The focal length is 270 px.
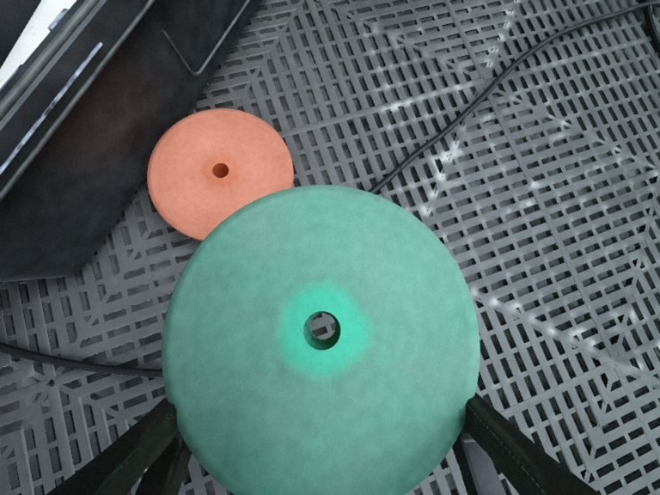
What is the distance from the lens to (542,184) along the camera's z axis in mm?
251

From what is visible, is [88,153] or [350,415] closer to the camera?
[350,415]

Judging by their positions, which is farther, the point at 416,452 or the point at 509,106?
the point at 509,106

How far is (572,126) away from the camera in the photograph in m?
0.265

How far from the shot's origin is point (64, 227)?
0.166 meters

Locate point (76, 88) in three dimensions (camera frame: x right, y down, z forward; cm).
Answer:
(-12.2, -7.6, 12.7)

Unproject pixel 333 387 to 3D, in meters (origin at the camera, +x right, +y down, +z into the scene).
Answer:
(0.001, 0.041, 0.079)

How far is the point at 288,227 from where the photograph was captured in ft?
0.295

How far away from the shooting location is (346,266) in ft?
0.286

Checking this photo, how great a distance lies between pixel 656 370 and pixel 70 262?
476 millimetres

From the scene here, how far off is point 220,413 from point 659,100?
1.558 ft

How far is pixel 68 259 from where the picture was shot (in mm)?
181

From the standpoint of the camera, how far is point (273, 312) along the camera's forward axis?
8.3 cm

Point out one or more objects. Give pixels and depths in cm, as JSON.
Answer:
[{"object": "black power cord", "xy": [648, 9], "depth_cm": 29.1}]

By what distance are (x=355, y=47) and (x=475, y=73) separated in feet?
0.403

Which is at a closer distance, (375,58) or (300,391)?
(300,391)

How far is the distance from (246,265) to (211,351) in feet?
0.091

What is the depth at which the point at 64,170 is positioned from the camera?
0.150m
